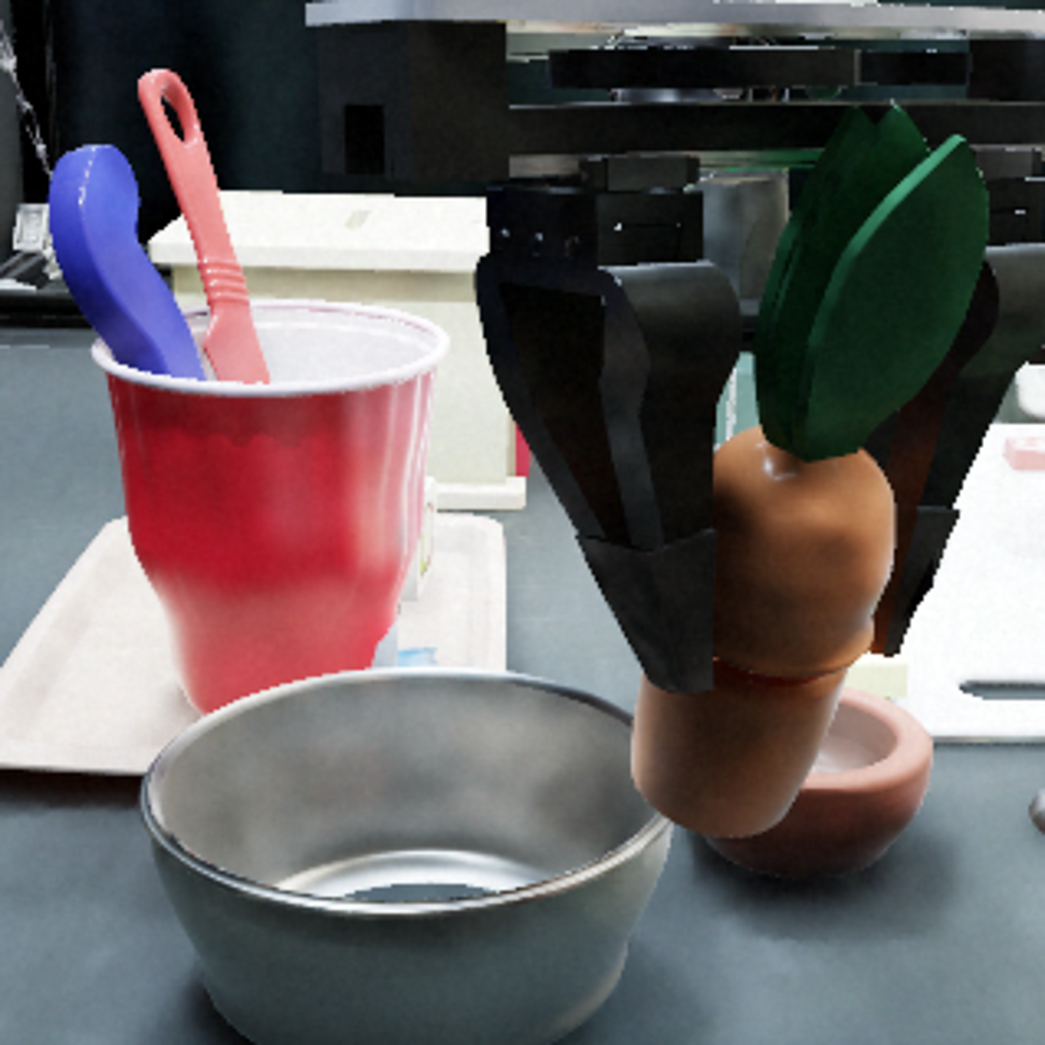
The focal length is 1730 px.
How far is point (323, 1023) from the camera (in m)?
0.35
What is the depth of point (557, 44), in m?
0.37
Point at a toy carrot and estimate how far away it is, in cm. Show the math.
Position in the image: (780, 481)
Opposite edges: (756, 672), (916, 125)
Size in the image = √((916 - 756)² + (672 - 125)²) = 570 px
Real size ≈ 9.5 cm
Distance = focal length · real size / size in the image = 1730 · 9.5 / 570 = 28.8 cm
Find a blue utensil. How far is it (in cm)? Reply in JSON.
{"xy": [103, 228], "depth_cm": 47.3}
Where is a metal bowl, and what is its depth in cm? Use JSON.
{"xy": [313, 780], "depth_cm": 43.1}
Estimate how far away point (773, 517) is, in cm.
28.7
